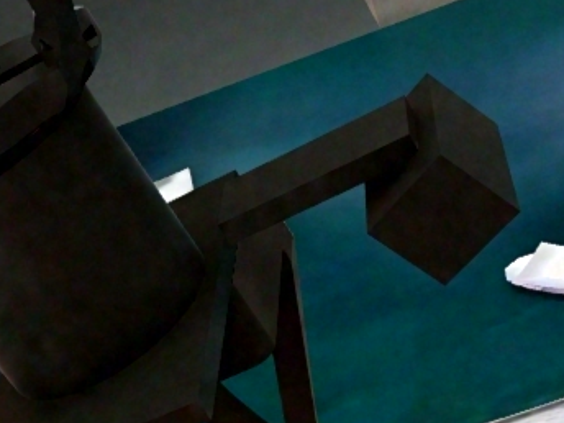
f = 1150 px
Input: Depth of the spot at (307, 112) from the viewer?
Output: 754 mm
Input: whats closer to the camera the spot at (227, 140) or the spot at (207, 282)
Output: the spot at (207, 282)
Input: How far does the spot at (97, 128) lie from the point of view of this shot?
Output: 258 mm
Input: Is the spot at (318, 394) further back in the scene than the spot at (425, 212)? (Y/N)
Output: Y
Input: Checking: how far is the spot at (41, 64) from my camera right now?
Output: 246 mm
